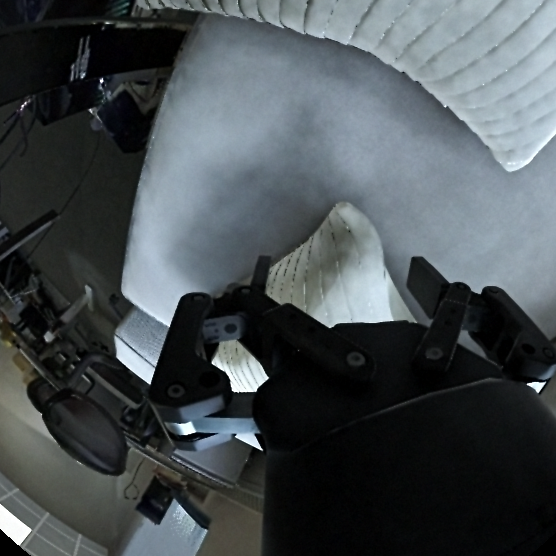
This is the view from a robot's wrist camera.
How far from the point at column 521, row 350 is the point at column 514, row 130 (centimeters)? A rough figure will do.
A straight line from the point at column 514, row 130 to the point at column 521, row 350 would be 11 centimeters long.

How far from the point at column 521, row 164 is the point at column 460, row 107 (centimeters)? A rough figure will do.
A straight line from the point at column 460, row 107 to the point at column 521, row 164 would be 7 centimeters long.

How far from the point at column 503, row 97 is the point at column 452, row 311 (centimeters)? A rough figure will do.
A straight line from the point at column 452, row 311 to the point at column 503, row 97 would be 10 centimeters long.

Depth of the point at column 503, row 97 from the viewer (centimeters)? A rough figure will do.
The camera sees the point at column 503, row 97 at a depth of 8 centimeters.

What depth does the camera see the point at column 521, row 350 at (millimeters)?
The point at column 521, row 350 lies at roughly 69 millimeters from the camera.

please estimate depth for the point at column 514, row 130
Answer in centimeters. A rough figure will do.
The point at column 514, row 130 sits 9 centimeters from the camera.

